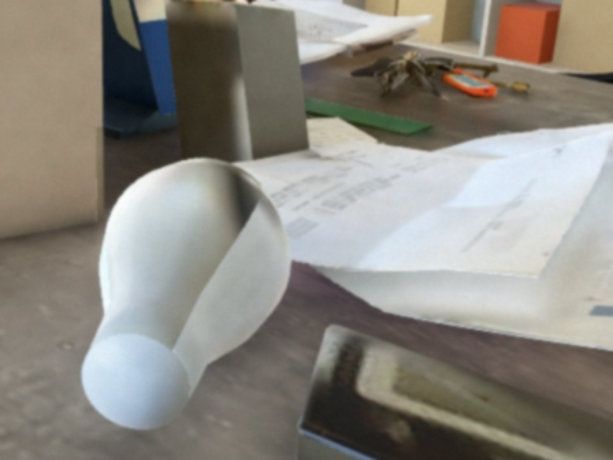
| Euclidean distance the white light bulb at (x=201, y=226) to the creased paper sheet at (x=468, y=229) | 10.8cm |
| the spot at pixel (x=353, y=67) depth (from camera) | 71.2cm |
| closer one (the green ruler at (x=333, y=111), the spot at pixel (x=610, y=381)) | The spot at pixel (x=610, y=381) |
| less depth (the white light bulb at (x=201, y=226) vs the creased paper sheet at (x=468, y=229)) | The white light bulb |
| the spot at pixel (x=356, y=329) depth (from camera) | 28.6cm |
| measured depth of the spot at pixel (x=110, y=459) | 21.3cm |
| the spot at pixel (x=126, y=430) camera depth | 22.5cm |
